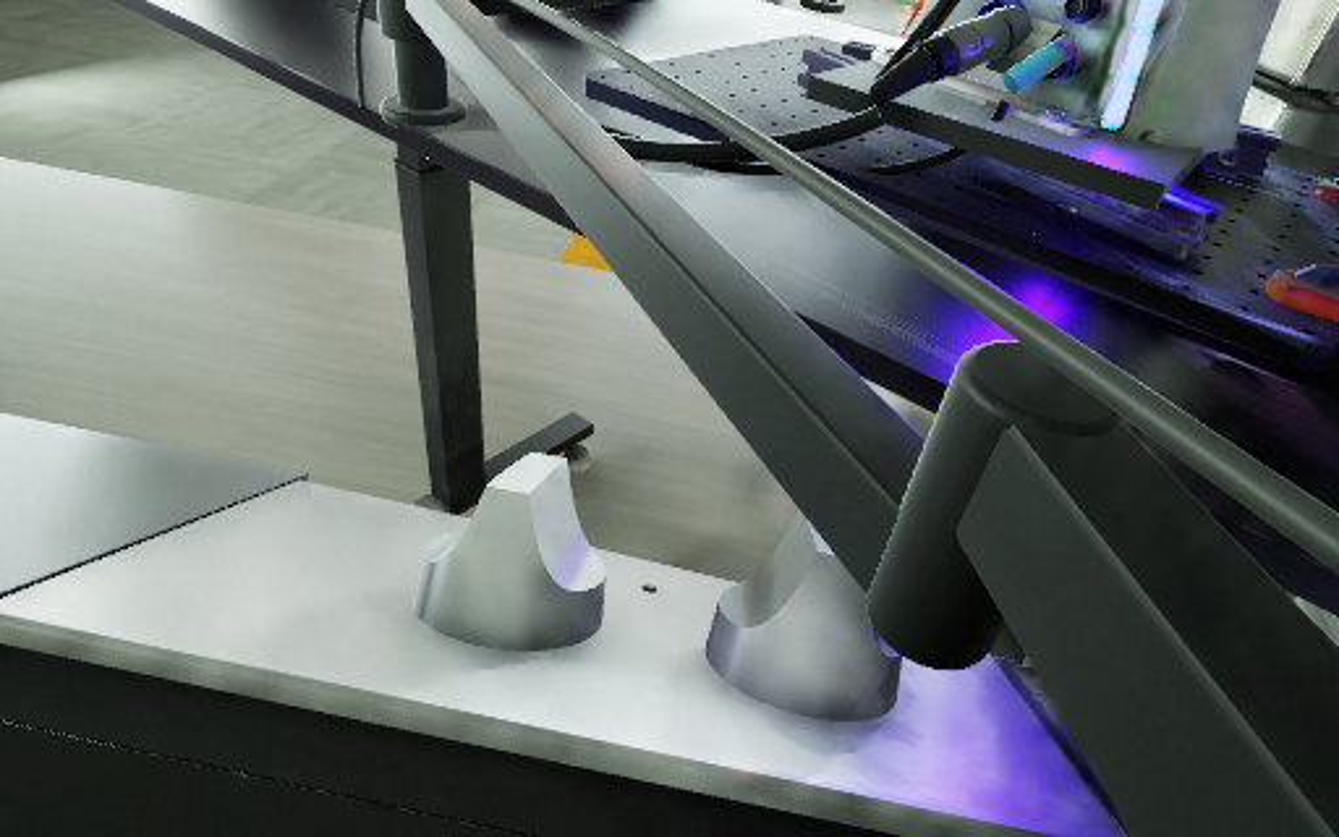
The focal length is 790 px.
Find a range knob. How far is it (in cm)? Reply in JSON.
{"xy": [537, 581], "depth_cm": 18.3}
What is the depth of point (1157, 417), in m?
0.085
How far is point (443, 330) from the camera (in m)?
1.088
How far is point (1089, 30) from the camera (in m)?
0.429
